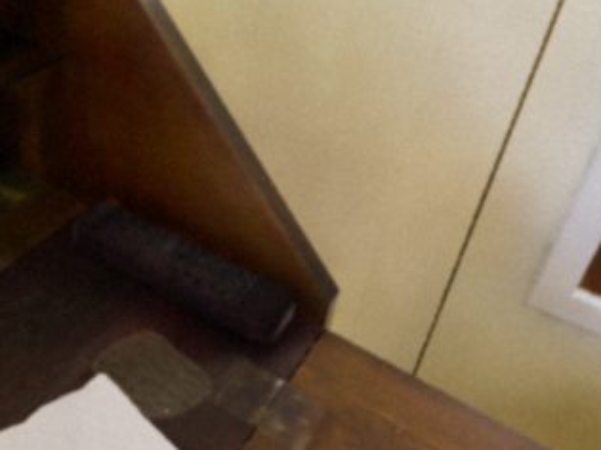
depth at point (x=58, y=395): 43 centimeters
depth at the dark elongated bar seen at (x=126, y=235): 53 centimeters
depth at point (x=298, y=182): 105 centimeters
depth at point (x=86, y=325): 48 centimeters
